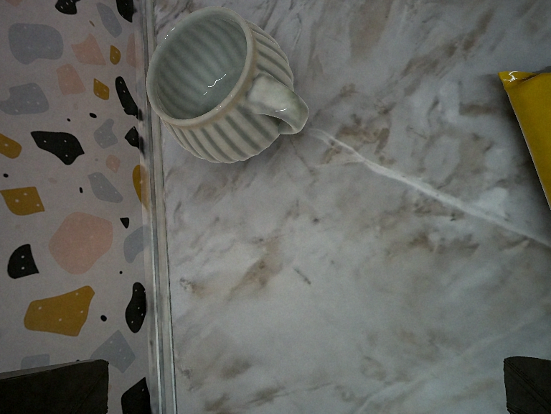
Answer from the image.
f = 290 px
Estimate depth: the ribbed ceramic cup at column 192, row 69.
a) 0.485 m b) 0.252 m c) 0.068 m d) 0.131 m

b

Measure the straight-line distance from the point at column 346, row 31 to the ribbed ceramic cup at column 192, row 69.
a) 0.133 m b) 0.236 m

a

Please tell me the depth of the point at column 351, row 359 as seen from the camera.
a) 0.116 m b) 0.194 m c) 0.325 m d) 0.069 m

b

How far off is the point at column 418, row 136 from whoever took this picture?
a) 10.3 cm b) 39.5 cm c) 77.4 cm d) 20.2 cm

d

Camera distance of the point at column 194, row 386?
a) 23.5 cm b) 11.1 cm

a

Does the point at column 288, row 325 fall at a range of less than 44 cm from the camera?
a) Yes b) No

a

